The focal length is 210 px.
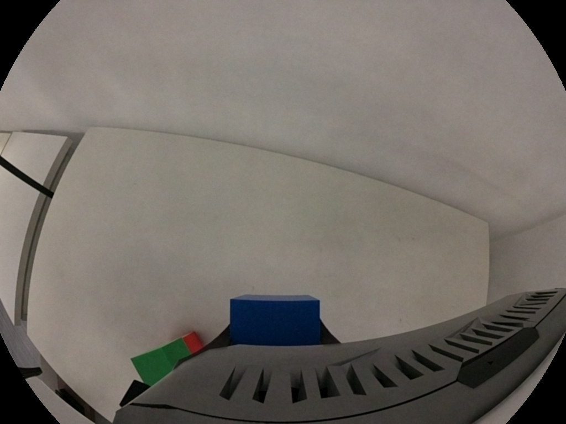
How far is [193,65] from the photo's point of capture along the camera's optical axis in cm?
19.5

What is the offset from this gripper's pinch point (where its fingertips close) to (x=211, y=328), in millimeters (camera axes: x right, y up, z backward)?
(-93, -78, -113)

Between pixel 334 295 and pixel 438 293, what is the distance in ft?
0.615

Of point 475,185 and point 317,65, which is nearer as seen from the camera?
point 317,65

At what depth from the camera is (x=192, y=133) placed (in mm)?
339

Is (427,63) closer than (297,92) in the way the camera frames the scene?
Yes

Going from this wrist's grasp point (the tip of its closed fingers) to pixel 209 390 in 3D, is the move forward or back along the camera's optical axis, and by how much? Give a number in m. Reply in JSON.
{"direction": "back", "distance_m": 0.122}

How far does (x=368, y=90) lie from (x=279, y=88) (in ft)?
0.319

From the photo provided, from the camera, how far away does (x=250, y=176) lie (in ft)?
1.057

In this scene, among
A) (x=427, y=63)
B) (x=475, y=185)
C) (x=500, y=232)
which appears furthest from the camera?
(x=500, y=232)

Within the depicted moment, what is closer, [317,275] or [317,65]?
[317,65]

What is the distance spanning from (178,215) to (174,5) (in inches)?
11.06

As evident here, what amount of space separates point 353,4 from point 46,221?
67.8 cm

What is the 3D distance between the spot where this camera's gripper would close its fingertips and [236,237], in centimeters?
17.3

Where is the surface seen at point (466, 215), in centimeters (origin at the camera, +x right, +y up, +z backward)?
(37.1, -0.6, -31.5)

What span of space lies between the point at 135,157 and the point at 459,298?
0.656 meters

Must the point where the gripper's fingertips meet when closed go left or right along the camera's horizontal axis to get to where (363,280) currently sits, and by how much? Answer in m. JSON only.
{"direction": "right", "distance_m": 0.120}

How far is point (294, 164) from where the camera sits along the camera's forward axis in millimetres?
331

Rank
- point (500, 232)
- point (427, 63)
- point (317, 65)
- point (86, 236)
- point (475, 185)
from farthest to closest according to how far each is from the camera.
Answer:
point (500, 232) > point (86, 236) > point (475, 185) > point (317, 65) > point (427, 63)

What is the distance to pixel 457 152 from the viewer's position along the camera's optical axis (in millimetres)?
203

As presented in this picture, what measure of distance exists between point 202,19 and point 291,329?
26.7cm

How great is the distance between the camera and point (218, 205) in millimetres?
306

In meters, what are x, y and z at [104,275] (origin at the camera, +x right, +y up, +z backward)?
(-0.303, -0.108, -0.259)

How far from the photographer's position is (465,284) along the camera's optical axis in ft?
0.889

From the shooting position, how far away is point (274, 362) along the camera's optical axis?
2.2cm

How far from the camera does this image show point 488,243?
297mm

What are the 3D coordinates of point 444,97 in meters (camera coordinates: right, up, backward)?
(0.163, 0.115, -0.148)
